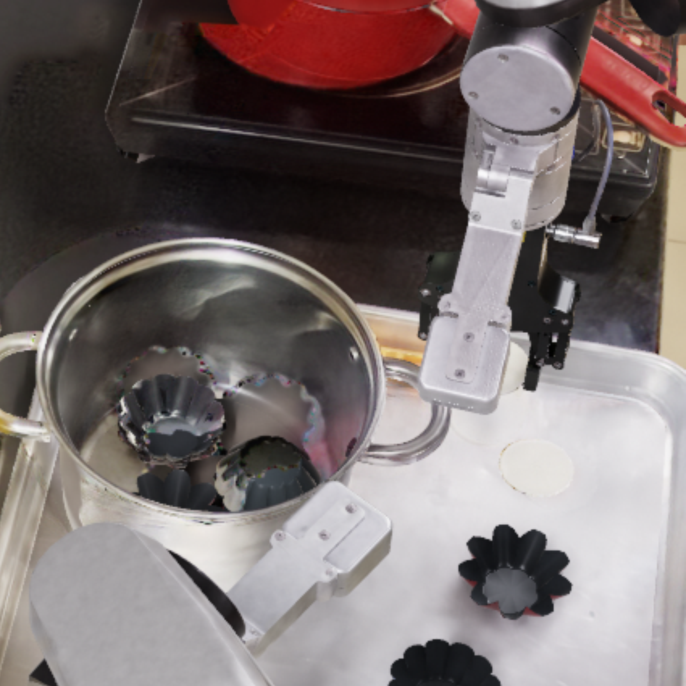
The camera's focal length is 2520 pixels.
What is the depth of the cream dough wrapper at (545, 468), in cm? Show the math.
Real span ≈ 4.6 cm
Opposite edges: (498, 468), (572, 468)
Span in pixels = 572 - 498 = 74 px
Depth = focal length * real span / span in pixels = 2520 * 4.6 / 74 = 156.6 cm
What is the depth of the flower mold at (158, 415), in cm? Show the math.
Real span ≈ 6.2 cm
Opposite edges: (122, 411), (222, 424)
Span in pixels = sqrt((222 - 122)^2 + (424 - 411)^2) = 101 px
Depth = focal length * real span / span in pixels = 2520 * 6.2 / 101 = 154.7 cm
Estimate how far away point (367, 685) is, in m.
1.456
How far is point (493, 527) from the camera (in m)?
1.530
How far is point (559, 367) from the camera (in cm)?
145.7
